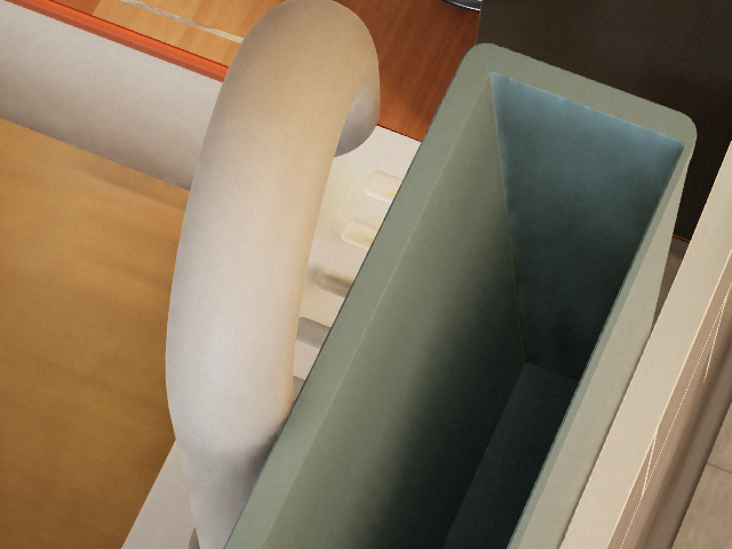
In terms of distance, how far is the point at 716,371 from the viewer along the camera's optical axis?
40.45 inches

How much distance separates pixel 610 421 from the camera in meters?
0.621

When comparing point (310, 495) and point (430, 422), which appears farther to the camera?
point (430, 422)

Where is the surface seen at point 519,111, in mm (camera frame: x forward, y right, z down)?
(578, 35, -37)

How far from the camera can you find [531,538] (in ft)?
1.771

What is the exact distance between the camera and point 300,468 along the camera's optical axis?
0.530m

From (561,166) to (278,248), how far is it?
0.105 metres

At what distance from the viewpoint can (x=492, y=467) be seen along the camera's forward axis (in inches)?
26.14

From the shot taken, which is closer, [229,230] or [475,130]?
[229,230]

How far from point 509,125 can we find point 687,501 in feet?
2.192

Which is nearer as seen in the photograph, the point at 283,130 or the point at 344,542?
the point at 283,130

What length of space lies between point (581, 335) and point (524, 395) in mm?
29

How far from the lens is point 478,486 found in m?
0.662

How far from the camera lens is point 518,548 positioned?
522 mm

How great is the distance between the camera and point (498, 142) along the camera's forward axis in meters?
0.591

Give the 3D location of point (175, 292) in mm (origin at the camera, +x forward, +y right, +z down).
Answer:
(515, -38, 4)

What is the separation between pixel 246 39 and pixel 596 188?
102mm

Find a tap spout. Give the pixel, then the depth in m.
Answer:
(331,66), 0.523 m
